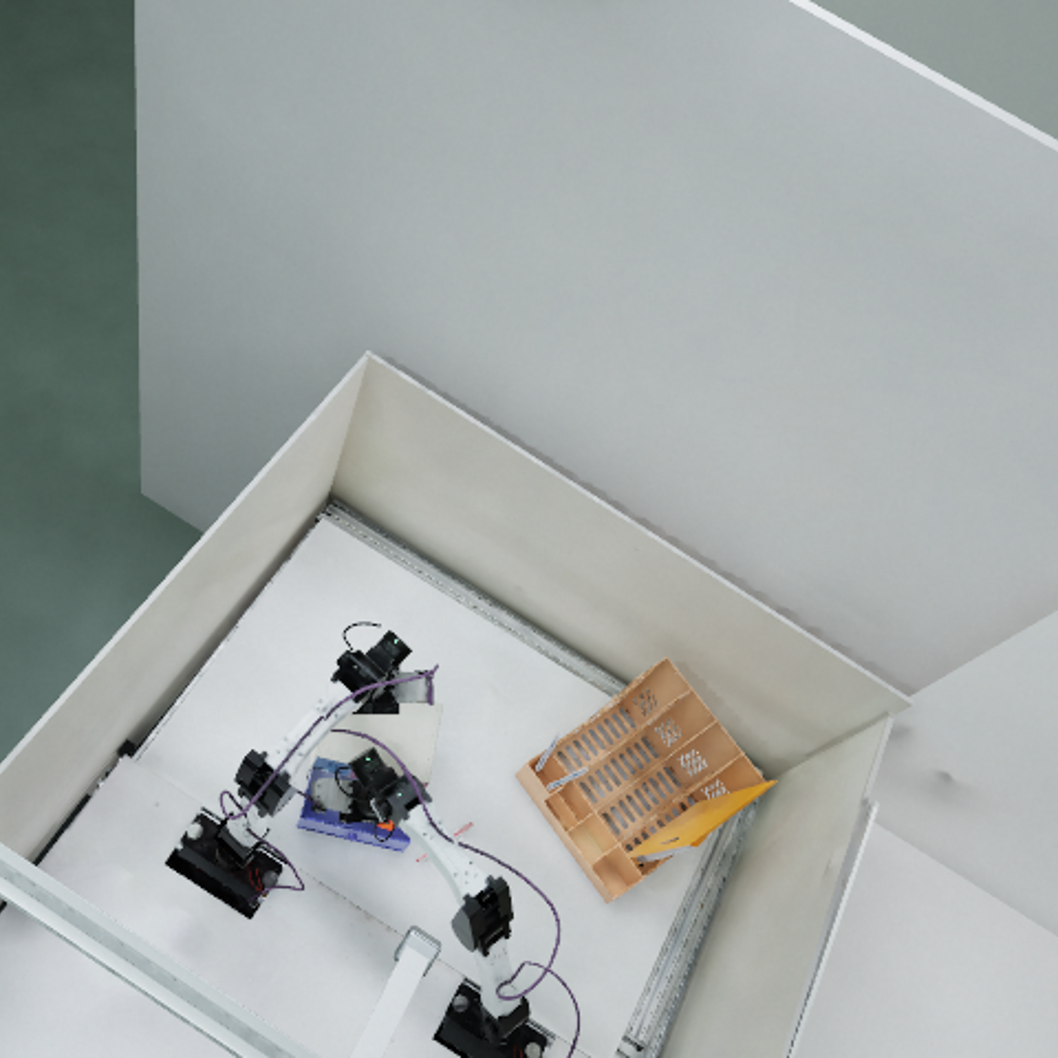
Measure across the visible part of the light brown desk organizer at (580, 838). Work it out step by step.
True size: about 40.9 cm
Opposite edges: (560, 839), (716, 720)
Size in pixels = sqrt((716 - 560)^2 + (839 - 720)^2) = 196 px
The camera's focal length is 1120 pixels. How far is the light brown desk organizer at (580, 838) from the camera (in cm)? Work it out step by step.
Depth = focal length * true size / size in pixels = 1120 * 40.9 / 196 = 233.7 cm
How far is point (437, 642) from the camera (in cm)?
252.7
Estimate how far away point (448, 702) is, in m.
2.47
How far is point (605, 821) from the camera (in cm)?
240.1
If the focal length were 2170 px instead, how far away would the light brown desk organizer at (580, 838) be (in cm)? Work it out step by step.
Depth = focal length * true size / size in pixels = 2170 * 40.9 / 196 = 452.8 cm
